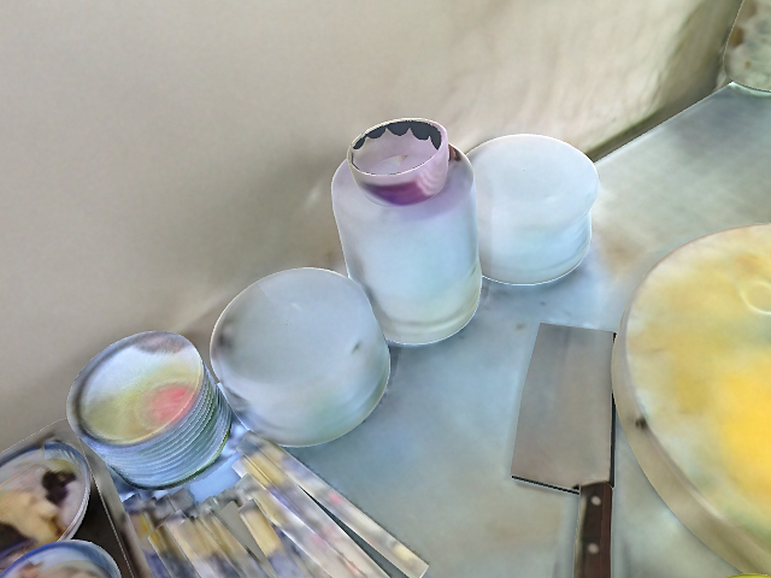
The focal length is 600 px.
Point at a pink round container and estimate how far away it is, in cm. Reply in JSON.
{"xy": [372, 186], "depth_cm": 53.9}
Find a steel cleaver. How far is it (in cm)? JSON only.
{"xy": [577, 422], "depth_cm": 60.2}
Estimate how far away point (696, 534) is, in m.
0.517
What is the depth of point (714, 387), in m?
0.557
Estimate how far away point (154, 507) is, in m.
0.582
